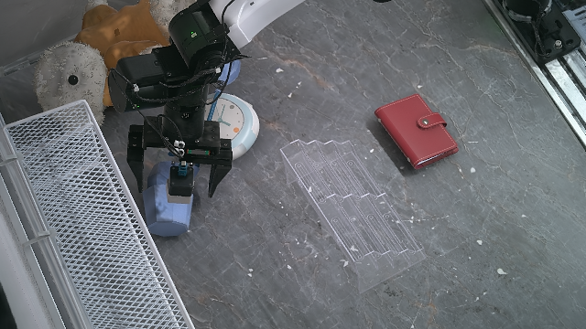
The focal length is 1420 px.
The red card holder at (408, 118) appears at a camera distance of 1.99 metres.
The range from the camera to the clear acrylic rack at (356, 193) is 1.94 metres.
The camera sees the white wire basket at (95, 126) at a depth of 1.56 metres.
The estimated distance from the red card holder at (408, 118) to the clear acrylic rack at (356, 193) is 0.14 metres.
The point at (135, 211) sits 1.50 metres from the camera.
The point at (26, 177) sits 1.51 metres from the camera.
Measured in 3D, the distance from the white wire basket at (95, 126) to the point at (26, 177) is 0.10 metres.
Relative to the camera, the point at (297, 58) sits at a depth of 2.09 metres.
